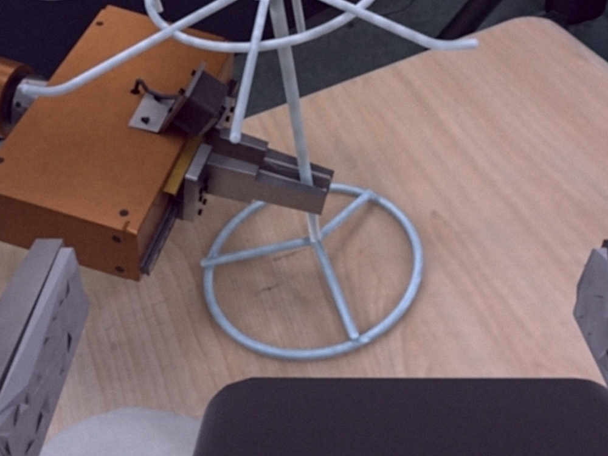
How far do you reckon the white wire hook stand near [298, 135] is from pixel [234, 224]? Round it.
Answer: It's about 5in.
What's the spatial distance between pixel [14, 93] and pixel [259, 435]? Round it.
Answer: 15in
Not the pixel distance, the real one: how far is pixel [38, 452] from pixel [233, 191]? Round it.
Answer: About 11in.
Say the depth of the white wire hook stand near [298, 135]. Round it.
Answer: 14in, roughly.
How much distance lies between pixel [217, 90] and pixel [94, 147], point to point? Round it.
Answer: They're about 3in apart.
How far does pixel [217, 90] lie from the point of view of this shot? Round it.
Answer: About 14in.
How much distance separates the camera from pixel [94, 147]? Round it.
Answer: Roughly 14in.
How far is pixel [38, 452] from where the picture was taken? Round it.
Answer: 4in or so.
